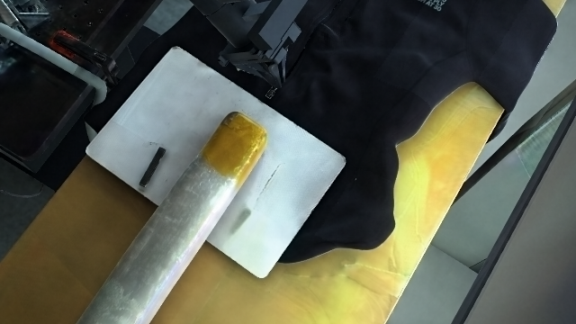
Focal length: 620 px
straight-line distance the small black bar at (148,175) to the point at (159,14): 101.7 cm.
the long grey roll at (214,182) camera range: 76.1 cm.
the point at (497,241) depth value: 64.7 cm.
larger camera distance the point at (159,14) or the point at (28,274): The point at (159,14).
